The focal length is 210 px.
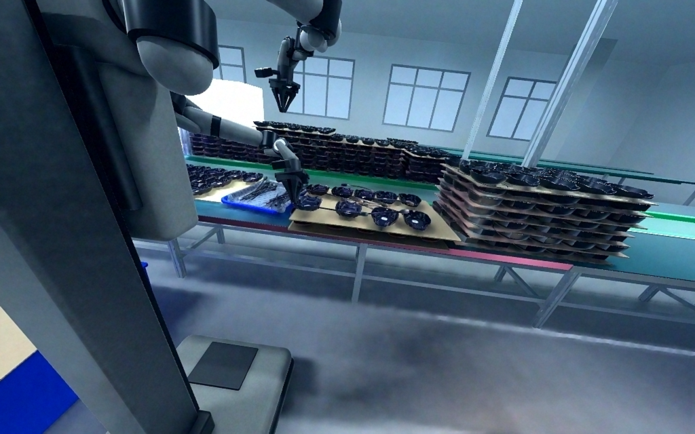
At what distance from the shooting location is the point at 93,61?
269 millimetres

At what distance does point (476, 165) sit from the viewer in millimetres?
878

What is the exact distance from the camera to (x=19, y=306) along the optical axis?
11.09 inches

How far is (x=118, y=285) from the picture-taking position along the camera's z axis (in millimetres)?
342

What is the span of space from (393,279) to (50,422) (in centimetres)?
151.0

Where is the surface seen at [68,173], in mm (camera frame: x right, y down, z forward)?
(-359, -56, 266)

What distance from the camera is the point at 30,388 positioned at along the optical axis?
2.203 ft

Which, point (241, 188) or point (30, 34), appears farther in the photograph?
point (241, 188)

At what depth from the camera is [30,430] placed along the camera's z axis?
27.07 inches

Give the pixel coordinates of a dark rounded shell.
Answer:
(416, 224)

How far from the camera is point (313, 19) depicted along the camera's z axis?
40.8 centimetres

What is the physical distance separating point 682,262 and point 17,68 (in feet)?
5.76

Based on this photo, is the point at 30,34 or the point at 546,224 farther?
the point at 546,224

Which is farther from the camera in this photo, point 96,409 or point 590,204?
point 590,204

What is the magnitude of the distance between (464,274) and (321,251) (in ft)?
4.14

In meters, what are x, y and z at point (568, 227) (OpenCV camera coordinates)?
(0.731, 0.035, 0.683)

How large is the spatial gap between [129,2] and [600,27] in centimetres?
131.0

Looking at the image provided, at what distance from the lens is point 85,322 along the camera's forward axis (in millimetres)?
304
